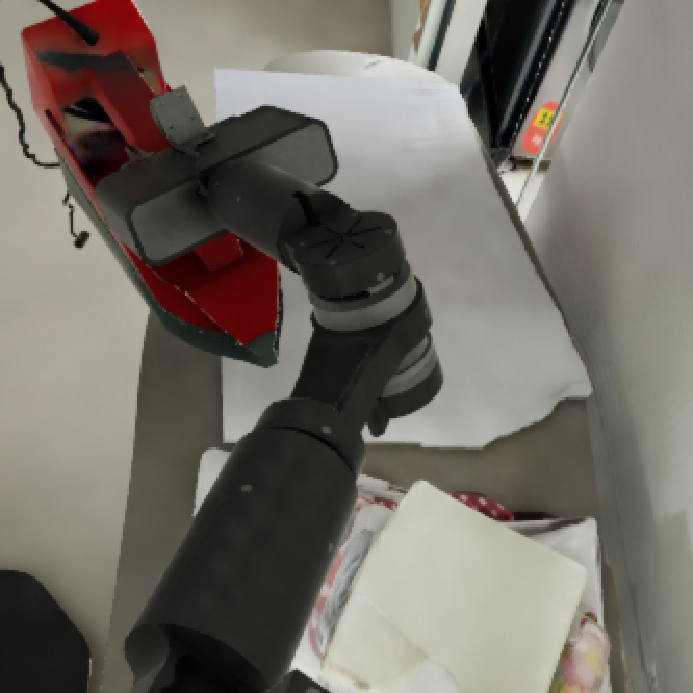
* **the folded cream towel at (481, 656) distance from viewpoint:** 63 centimetres
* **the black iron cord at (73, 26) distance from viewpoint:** 73 centimetres
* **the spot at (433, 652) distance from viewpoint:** 62 centimetres
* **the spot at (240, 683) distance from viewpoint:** 35 centimetres
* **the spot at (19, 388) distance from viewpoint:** 178 centimetres
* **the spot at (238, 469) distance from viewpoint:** 40 centimetres
